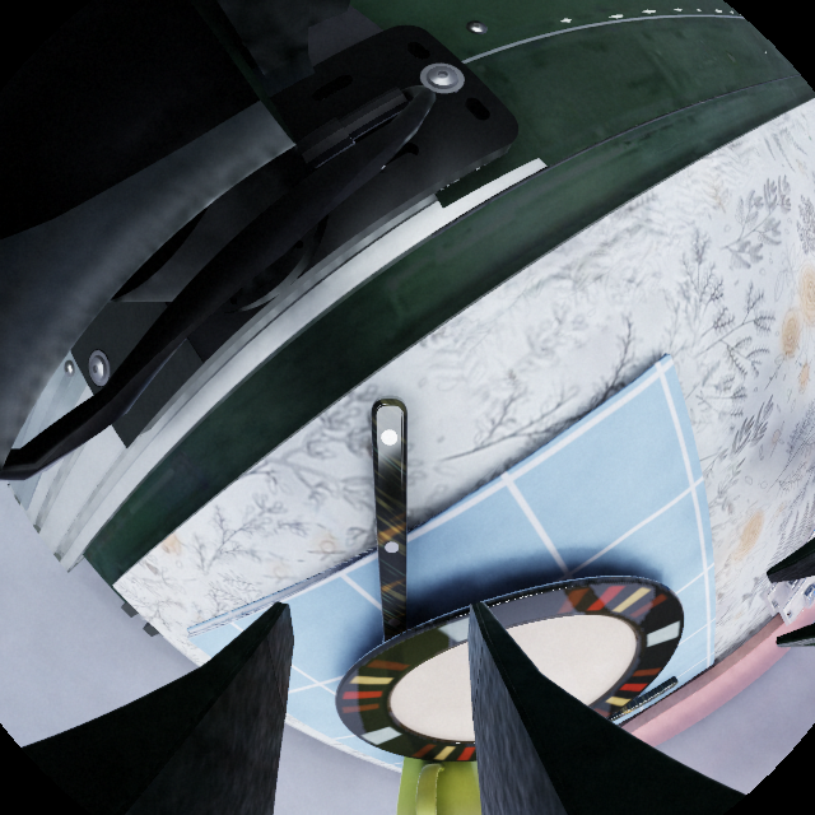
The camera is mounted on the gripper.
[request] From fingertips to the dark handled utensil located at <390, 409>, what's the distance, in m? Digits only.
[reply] 0.075
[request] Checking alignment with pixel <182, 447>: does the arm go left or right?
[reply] left
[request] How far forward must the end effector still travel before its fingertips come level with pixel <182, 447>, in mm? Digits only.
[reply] 78
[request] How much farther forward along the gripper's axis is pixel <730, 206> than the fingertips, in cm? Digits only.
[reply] 3.1
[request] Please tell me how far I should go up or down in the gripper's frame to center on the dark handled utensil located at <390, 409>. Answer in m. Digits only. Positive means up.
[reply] 0.058
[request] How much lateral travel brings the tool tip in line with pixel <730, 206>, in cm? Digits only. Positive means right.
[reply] 16.6
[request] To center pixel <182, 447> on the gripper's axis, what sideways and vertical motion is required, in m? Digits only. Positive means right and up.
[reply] (-0.103, 0.040)
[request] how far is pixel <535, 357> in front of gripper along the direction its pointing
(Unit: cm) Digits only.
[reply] 5.5
